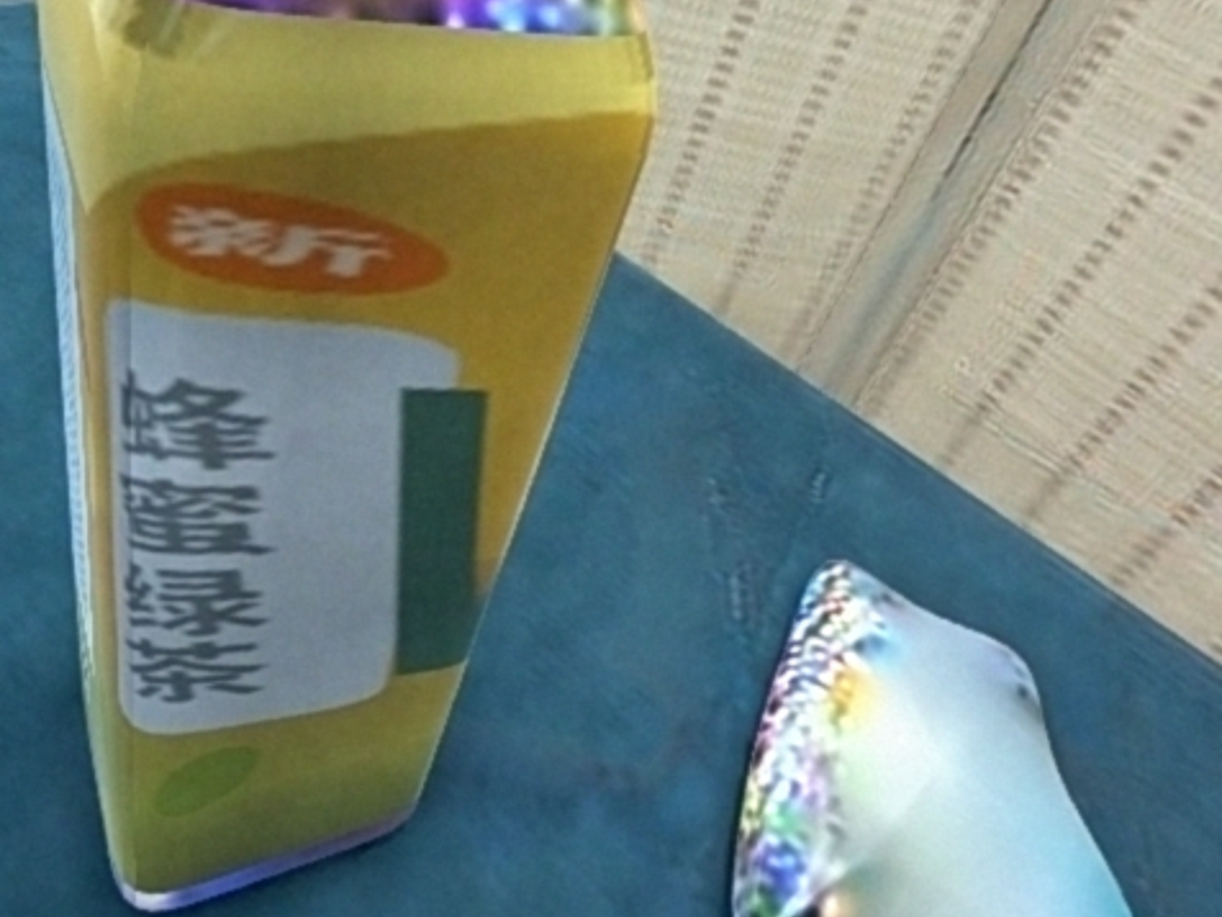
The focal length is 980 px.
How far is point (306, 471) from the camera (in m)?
0.110
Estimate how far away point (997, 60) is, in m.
0.598
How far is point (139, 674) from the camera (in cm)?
12.5
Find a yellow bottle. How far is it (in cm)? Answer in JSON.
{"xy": [350, 14], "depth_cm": 8.1}
